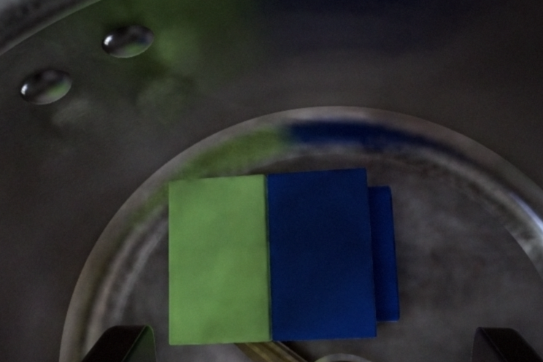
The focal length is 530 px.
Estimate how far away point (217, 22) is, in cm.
7.6
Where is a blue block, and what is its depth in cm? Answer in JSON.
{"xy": [336, 285], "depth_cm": 9.7}
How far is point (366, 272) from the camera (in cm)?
9.7
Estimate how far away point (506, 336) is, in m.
0.080
